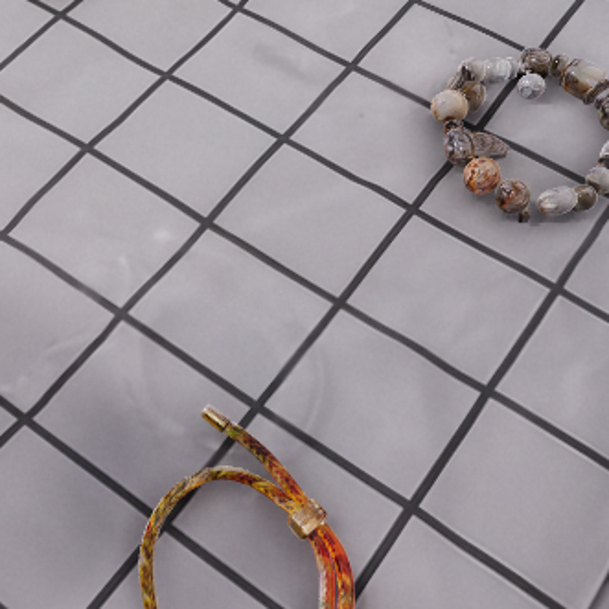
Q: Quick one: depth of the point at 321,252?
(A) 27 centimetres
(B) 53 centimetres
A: A
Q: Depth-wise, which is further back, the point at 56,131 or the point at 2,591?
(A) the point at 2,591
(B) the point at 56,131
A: B
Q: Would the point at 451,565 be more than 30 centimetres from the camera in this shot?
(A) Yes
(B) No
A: B
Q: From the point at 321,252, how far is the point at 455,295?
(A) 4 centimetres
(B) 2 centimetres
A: A
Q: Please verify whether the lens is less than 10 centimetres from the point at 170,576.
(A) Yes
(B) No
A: B
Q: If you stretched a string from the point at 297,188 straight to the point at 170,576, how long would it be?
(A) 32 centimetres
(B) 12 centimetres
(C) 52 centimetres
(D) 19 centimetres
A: B
